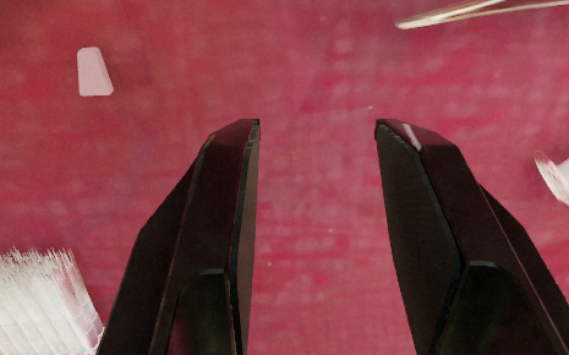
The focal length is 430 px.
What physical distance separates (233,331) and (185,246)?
0.049 ft

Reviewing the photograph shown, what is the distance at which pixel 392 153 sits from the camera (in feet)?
0.288

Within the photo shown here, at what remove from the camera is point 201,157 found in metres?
0.072

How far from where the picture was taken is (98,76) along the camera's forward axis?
0.446ft

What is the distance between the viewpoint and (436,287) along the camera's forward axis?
0.064 m

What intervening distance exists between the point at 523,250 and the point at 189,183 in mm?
54

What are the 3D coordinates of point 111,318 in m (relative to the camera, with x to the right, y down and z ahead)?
(-0.021, 0.017, 0.058)

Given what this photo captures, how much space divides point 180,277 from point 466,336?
0.042m

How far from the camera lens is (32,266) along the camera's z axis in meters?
0.175

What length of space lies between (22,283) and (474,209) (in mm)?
173

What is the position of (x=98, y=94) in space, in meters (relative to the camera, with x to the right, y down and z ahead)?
(-0.058, -0.027, 0.140)

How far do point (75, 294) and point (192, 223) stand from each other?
14.7 cm

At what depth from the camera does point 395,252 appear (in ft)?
0.286

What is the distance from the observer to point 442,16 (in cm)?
12.1

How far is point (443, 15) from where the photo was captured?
121mm

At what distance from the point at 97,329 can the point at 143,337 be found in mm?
163

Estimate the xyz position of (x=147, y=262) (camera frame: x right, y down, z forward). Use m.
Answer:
(-0.019, 0.012, 0.064)

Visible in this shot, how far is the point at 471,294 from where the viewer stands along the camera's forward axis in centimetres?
5.8
